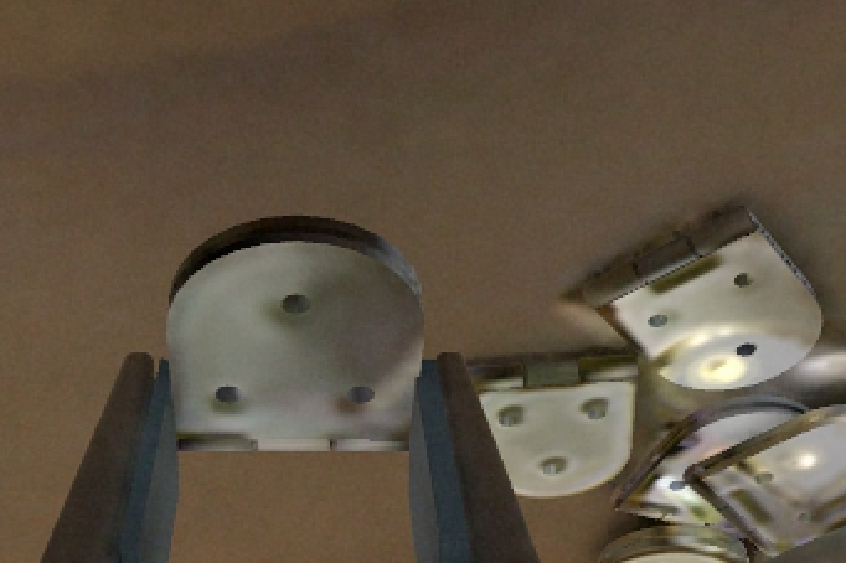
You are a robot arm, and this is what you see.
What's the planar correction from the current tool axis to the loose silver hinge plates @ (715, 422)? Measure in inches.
right by 3.3, then down by 1.7
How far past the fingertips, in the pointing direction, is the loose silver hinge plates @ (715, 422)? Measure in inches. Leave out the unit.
3.1
